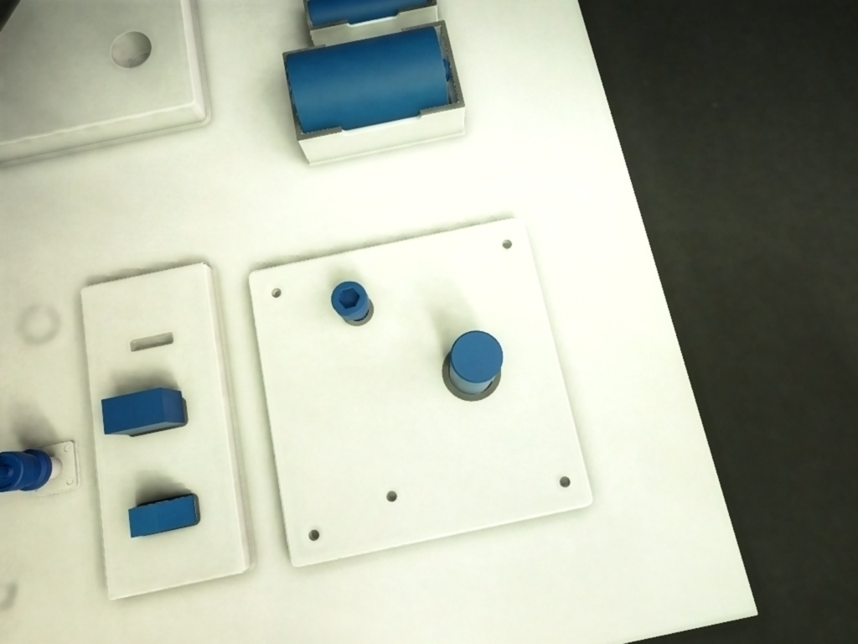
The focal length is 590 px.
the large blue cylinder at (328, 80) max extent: 6 centimetres.
